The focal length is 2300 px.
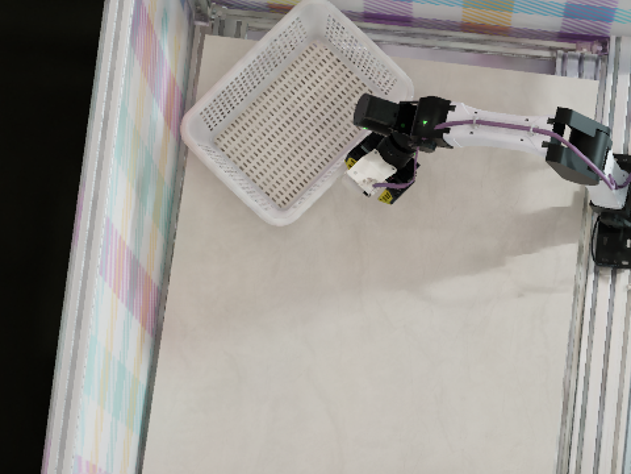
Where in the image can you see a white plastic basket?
[263, 203]

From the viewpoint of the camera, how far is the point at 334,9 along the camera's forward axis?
3986 mm

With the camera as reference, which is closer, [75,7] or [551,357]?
[551,357]

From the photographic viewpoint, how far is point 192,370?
3.989m

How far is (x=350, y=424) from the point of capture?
156.01 inches

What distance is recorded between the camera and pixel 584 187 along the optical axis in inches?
158.39

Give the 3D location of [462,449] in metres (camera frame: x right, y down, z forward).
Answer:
(0.252, 0.365, 3.948)

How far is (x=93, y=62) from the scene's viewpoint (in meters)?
4.881

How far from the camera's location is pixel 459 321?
3988 mm

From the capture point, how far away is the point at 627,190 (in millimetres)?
3853

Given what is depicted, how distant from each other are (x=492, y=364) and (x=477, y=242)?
21.4cm

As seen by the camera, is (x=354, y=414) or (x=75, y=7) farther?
(x=75, y=7)

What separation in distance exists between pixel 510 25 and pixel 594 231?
431 millimetres

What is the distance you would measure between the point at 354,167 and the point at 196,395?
51.3 centimetres

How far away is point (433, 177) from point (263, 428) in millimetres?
532

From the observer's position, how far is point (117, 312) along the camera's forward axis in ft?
11.757

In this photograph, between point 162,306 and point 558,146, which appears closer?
point 558,146

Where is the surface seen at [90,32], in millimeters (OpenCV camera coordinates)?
(-481, -437, 4894)
